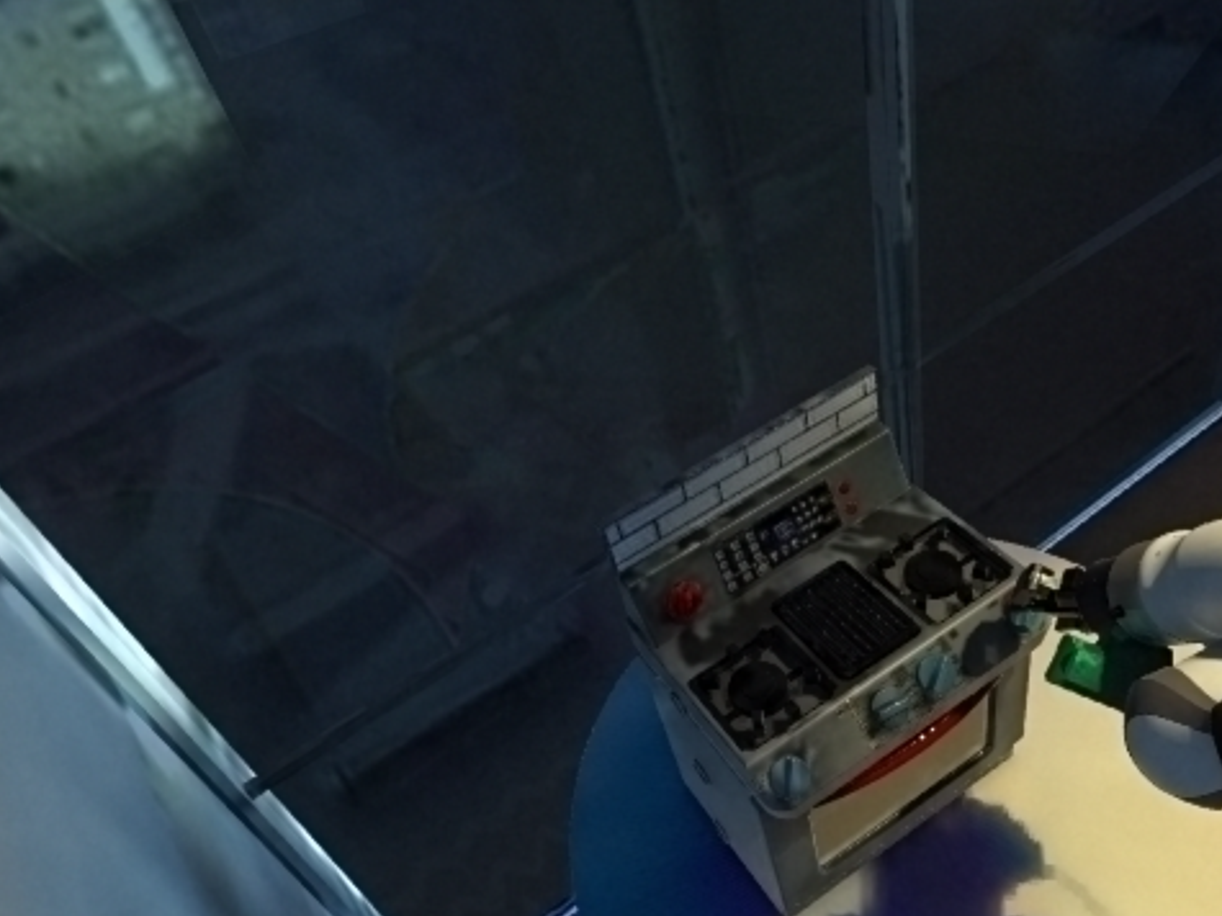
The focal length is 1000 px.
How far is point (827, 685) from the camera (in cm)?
99.9
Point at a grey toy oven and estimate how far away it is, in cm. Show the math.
Position in the image: (842, 575)
Endpoints: (669, 739), (966, 522)
Size in the image = sqrt((966 - 669)**2 + (739 - 522)**2) = 368 px
True size ~ 42.7 cm
Distance = focal length * true size / size in the image = 1000 * 42.7 / 368 = 116.0 cm
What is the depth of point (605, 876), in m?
1.30
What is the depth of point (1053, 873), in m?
1.19
